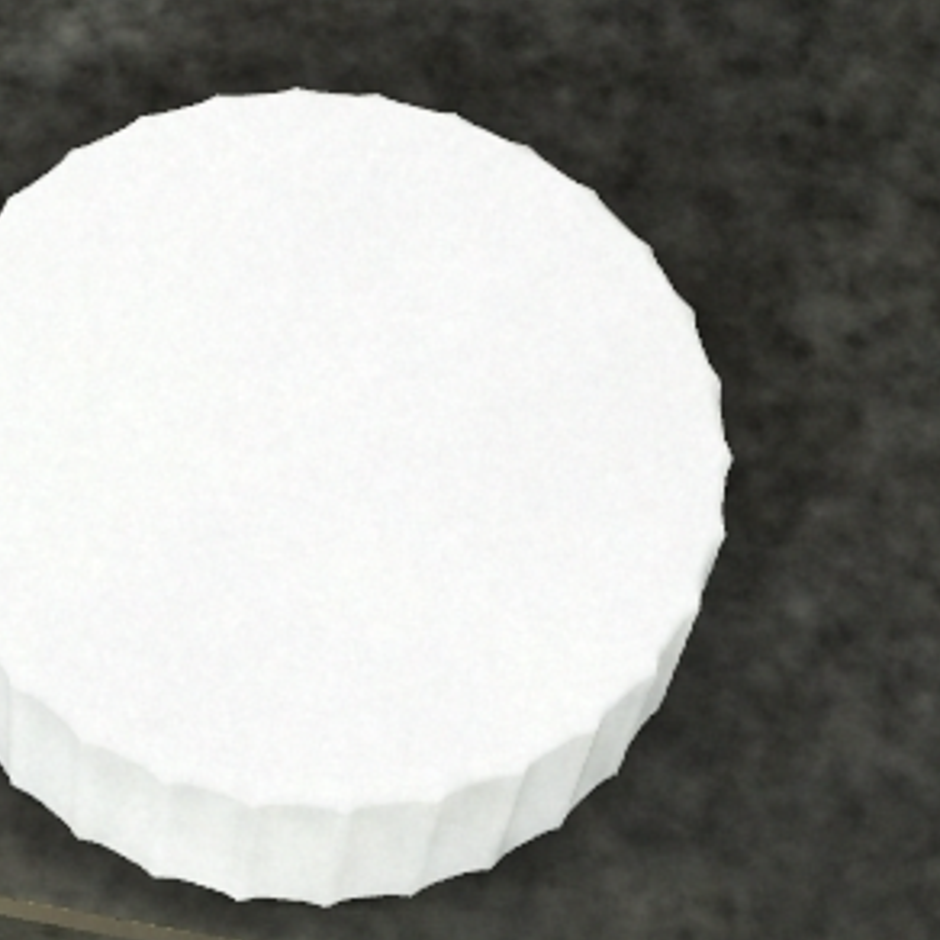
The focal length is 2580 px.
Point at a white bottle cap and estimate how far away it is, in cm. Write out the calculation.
Pixel: (226, 458)
Edge pixels: (282, 897), (342, 94)
Size in the image = √((342 - 282)² + (897 - 94)²) = 805 px
Actual size ≈ 5.2 cm
Depth = focal length × actual size / size in the image = 2580 × 5.2 / 805 = 16.7 cm
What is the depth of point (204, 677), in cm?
15.0
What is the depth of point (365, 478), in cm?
15.6
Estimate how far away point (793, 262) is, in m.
0.183
